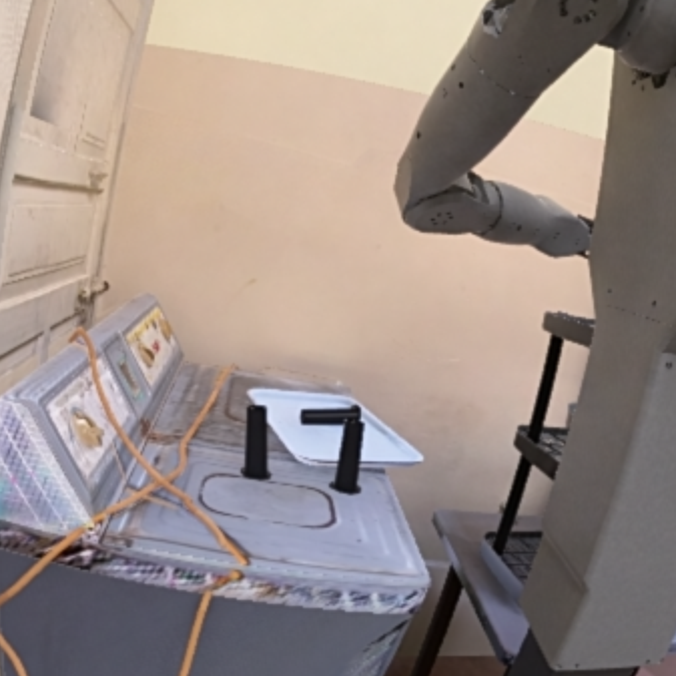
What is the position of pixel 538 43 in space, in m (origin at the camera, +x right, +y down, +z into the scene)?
(0.222, -0.305, 0.585)

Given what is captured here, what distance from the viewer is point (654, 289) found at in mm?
581

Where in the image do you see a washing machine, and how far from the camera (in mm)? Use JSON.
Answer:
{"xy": [261, 512], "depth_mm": 777}

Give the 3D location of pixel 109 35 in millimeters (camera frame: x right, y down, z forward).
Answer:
(-459, -606, 1083)

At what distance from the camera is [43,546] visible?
0.620 meters

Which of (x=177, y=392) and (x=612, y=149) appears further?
(x=177, y=392)

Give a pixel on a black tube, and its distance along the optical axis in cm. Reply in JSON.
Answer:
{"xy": [346, 458], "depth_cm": 89.4}

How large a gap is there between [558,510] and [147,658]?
1.734ft

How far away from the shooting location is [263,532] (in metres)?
0.728

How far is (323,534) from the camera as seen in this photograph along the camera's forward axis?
753 mm

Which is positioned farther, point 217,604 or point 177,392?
point 177,392

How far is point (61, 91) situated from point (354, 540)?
833mm

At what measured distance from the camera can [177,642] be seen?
67.3 cm

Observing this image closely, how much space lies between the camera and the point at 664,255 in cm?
56.7

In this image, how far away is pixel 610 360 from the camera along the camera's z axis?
2.155 ft

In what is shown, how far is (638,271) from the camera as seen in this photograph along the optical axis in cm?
61.8

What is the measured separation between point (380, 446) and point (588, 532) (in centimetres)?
50.6

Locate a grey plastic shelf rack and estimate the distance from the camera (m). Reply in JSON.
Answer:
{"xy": [562, 325], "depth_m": 1.134}

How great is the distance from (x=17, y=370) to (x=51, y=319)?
168mm

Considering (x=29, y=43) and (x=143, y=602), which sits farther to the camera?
(x=29, y=43)
